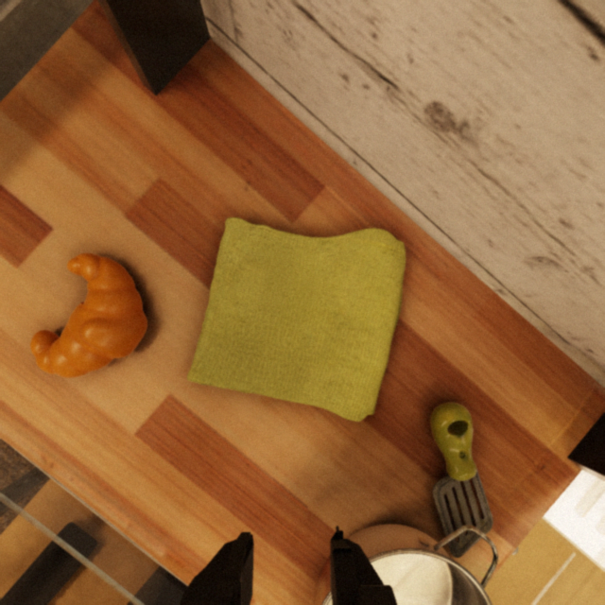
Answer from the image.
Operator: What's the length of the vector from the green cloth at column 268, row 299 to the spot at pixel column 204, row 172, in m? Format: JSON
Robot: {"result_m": 0.081}
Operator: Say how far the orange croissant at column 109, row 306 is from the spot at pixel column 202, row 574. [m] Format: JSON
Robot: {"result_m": 0.120}
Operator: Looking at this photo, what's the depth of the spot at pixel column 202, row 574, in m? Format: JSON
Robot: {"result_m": 0.110}
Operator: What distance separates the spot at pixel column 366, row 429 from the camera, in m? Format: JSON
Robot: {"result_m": 0.187}
